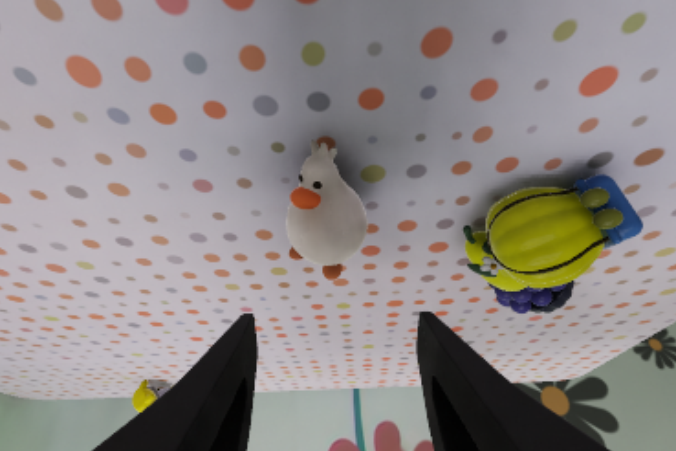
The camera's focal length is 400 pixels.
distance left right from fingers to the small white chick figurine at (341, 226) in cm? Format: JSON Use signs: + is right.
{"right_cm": 0.2}
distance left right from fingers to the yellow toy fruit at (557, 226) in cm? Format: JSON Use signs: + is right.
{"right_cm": 7.1}
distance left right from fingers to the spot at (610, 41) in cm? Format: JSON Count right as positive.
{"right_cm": 6.7}
